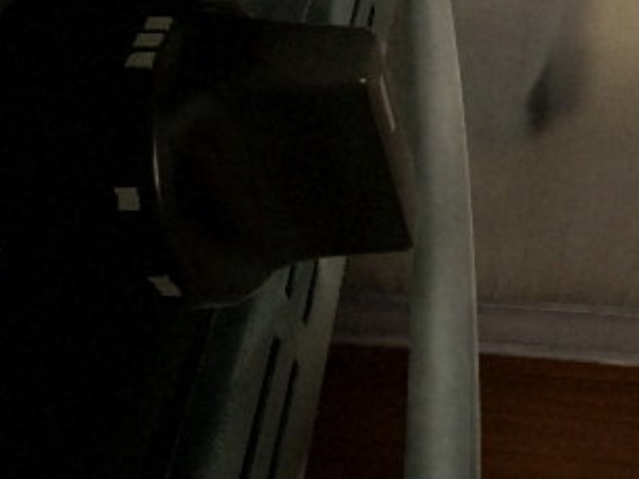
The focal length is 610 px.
(1) What is the distance between the camera and the spot at (585,407) (cm)? Format: JSON
Solution: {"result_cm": 84.7}
(2) depth of the spot at (619,419)
(Unit: cm) Format: JSON
Solution: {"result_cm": 82.8}
(3) Need depth of the spot at (431,442) from the camera. (Unit: cm) Format: JSON
Solution: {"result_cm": 12.5}
(4) I need to know if the spot at (248,144) is closer than 16 centimeters to the camera. Format: JSON
Solution: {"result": true}
